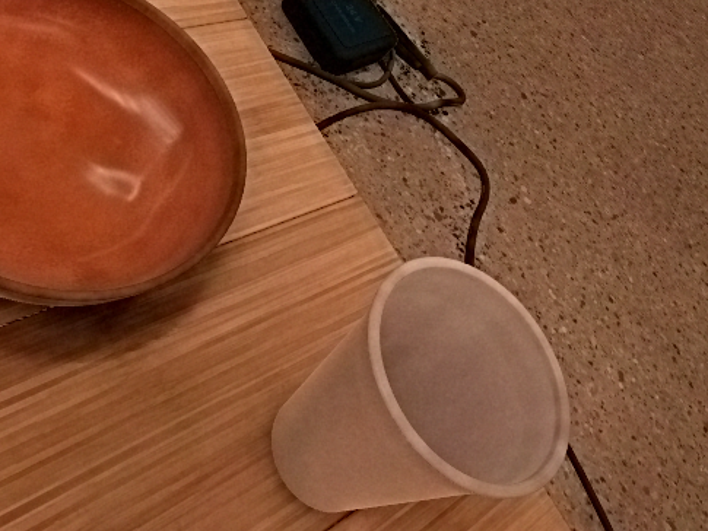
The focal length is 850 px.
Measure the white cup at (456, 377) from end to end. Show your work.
True size ~ 12.2 cm
Edges: (296, 390), (562, 370)
Size in the image = sqrt((562 - 296)**2 + (390 - 370)**2) = 267 px
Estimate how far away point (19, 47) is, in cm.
48.3
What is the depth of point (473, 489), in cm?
32.4
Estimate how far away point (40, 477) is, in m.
0.375
